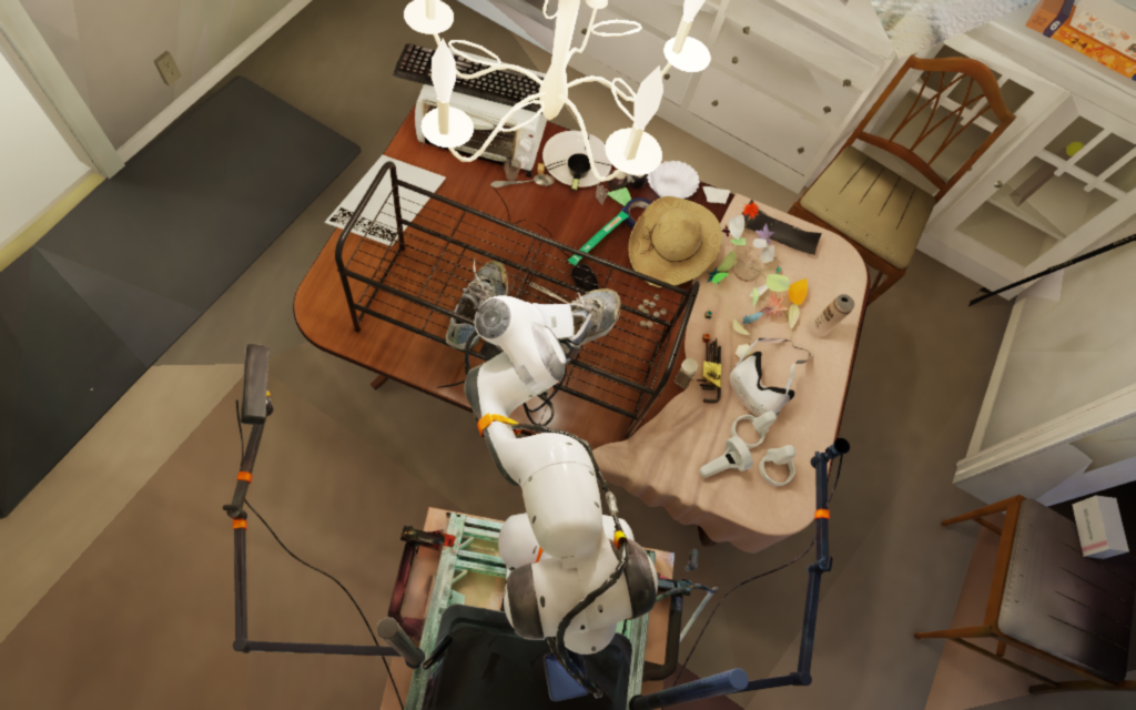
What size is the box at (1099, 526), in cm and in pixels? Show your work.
Actual size ≈ 19.5 cm
Edge pixels: (1093, 496), (1107, 557)
Size in pixels = sqrt((1107 - 1093)^2 + (557 - 496)^2) = 63 px
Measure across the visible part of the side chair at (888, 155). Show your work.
Actual size ≈ 44.0 cm
Edge pixels: (854, 129), (941, 198)
Size in pixels = sqrt((941 - 854)^2 + (198 - 129)^2) = 111 px
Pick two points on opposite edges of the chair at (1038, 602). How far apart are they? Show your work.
Actual size ≈ 56.8 cm
Edge pixels: (1022, 673), (1060, 514)
Size in pixels = sqrt((1060 - 1022)^2 + (673 - 514)^2) = 163 px
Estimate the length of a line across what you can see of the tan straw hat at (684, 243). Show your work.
Actual size ≈ 26.2 cm
Edge pixels: (634, 225), (716, 256)
Size in pixels = sqrt((716 - 634)^2 + (256 - 225)^2) = 88 px
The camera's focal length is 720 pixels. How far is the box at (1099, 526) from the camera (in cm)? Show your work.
Depth = focal length * actual size / size in pixels = 720 * 19.5 / 63 = 222.9 cm
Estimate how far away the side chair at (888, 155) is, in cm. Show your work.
Depth = focal length * actual size / size in pixels = 720 * 44.0 / 111 = 285.4 cm
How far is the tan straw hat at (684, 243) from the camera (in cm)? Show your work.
Depth = focal length * actual size / size in pixels = 720 * 26.2 / 88 = 214.4 cm
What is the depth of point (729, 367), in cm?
205.4
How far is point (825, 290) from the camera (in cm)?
222.3
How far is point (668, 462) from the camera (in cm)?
191.6
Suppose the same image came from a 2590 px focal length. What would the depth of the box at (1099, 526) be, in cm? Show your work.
Depth = focal length * actual size / size in pixels = 2590 * 19.5 / 63 = 801.7 cm
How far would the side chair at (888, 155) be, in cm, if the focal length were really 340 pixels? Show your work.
Depth = focal length * actual size / size in pixels = 340 * 44.0 / 111 = 134.8 cm
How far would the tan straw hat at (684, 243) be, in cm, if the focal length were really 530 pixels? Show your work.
Depth = focal length * actual size / size in pixels = 530 * 26.2 / 88 = 157.8 cm
